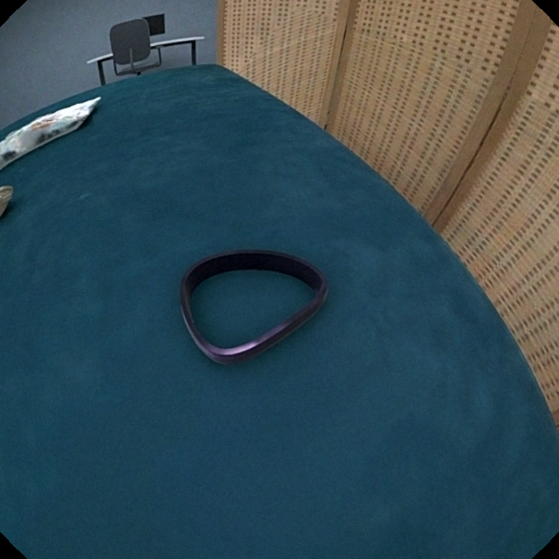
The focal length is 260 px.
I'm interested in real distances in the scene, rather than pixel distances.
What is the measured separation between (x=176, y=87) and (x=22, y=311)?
42.3cm

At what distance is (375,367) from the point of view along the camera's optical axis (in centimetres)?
9.7

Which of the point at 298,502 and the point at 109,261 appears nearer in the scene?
the point at 298,502

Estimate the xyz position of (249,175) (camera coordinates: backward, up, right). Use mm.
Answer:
(-167, 72, -21)

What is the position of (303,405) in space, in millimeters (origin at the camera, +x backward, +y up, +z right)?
(-87, -46, 9)

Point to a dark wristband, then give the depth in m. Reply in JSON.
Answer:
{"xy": [295, 265], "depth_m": 0.112}

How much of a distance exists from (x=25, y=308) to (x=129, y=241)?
75 mm

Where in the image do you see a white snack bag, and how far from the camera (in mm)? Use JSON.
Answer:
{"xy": [52, 124], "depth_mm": 206}

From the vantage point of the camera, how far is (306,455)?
2.98 inches

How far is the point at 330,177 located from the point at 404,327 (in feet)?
0.386

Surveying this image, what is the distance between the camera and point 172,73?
443 mm

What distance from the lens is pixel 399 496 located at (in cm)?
6.5

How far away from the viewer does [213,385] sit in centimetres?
8.8

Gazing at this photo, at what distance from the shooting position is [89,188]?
0.153 m

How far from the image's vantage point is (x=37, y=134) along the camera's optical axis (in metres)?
0.198

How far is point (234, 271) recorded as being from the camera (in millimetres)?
119

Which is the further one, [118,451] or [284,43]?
[284,43]

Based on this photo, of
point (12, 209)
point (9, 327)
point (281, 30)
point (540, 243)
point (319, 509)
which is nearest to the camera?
point (319, 509)

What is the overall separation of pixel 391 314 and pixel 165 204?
0.141 metres
